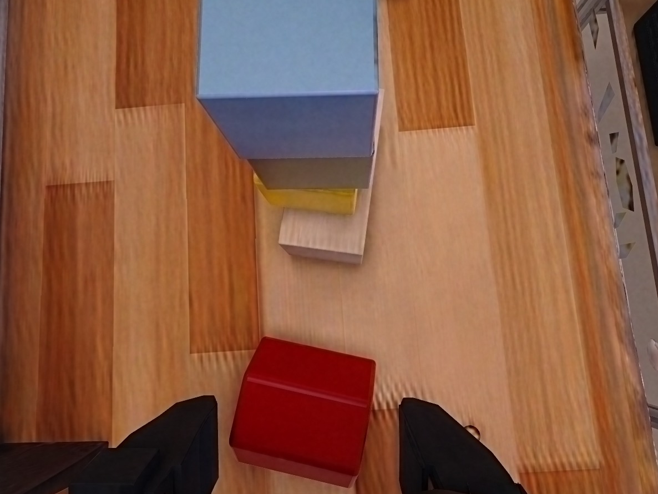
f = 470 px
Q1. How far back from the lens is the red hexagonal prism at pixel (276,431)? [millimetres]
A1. 142 mm

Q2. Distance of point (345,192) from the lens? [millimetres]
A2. 133 mm

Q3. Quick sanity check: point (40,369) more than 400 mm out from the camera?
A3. No

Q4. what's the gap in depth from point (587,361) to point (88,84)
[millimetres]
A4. 27 mm

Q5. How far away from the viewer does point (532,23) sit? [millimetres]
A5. 199 mm

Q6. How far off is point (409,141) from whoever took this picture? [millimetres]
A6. 194 mm

